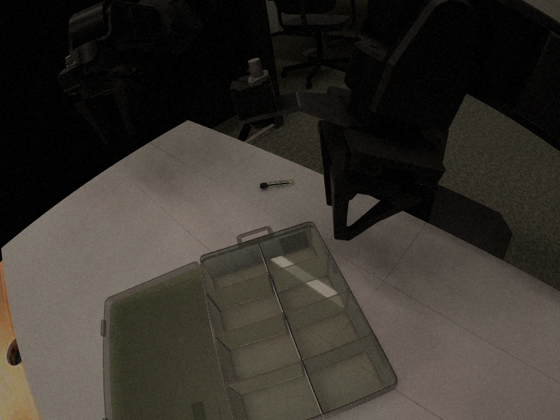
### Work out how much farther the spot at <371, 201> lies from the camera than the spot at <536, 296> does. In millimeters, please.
~147 millimeters

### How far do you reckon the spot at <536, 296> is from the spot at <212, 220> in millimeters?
~422 millimeters

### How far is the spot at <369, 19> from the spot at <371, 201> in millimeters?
~264 millimeters

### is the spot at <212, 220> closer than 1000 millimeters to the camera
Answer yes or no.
yes

